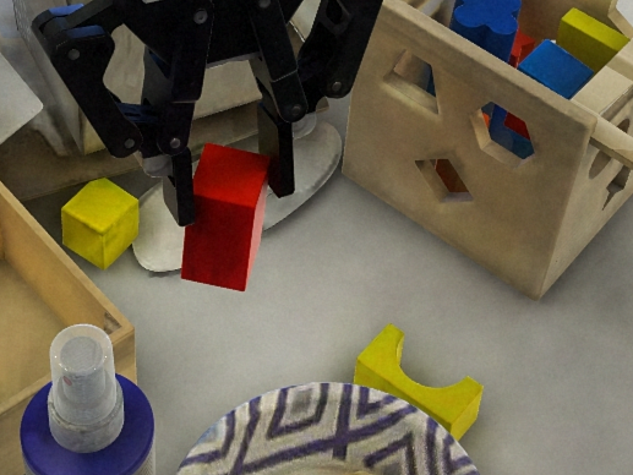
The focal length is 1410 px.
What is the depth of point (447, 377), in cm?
73.2
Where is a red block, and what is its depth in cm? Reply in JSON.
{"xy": [224, 190], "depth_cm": 57.1}
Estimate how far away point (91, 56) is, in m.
0.507
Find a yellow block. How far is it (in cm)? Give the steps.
Location: (108, 214)
Endpoints: (78, 253), (121, 188)
Size in pixels = √((121 - 78)² + (253 - 188)²) = 78 px
Actual size ≈ 4.2 cm
Depth = focal length · actual size / size in pixels = 1410 · 4.2 / 78 = 75.9 cm
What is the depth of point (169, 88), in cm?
53.0
